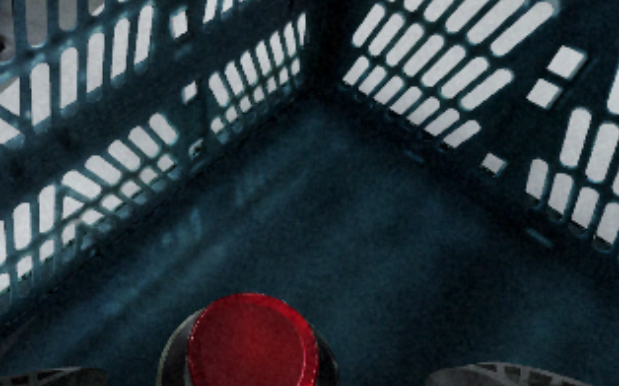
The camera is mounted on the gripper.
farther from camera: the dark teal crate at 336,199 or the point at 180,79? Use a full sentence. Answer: From the camera's viewpoint, the farther of the dark teal crate at 336,199 and the point at 180,79 is the dark teal crate at 336,199.
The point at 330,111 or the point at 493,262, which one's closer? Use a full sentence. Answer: Between the point at 493,262 and the point at 330,111, the lens is nearest to the point at 493,262.
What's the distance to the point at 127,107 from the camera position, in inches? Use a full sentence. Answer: Seen from the camera, the point at 127,107 lies at a depth of 8.3 inches.
